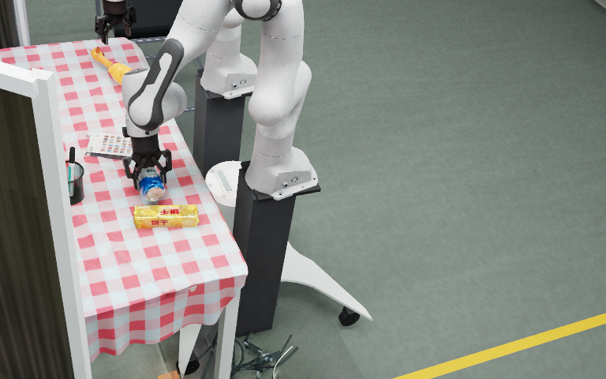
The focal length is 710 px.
Distance between the point at 167,42 and the yellow snack package at 144,218 please
Use m. Just the number.
Answer: 0.50
the depth at the point at 167,42? Use m. Just the number.
Answer: 1.73
camera to the yellow snack package at 144,218 distance pls
Use m. Just the number.
Answer: 1.95
As seen in the photo, which lies farther from the camera: the point at 163,298 or the point at 243,295?
Answer: point at 243,295
How far does the point at 48,69 lie from the point of view of this shot? Use m. Just the number.
Answer: 2.42
Seen from the camera, which is farther off, the point at 283,109 or the orange rubber chicken at 119,69?
Answer: orange rubber chicken at 119,69
How much distance separates the camera from the point at 117,105? Use m. Just the number.
Answer: 2.34
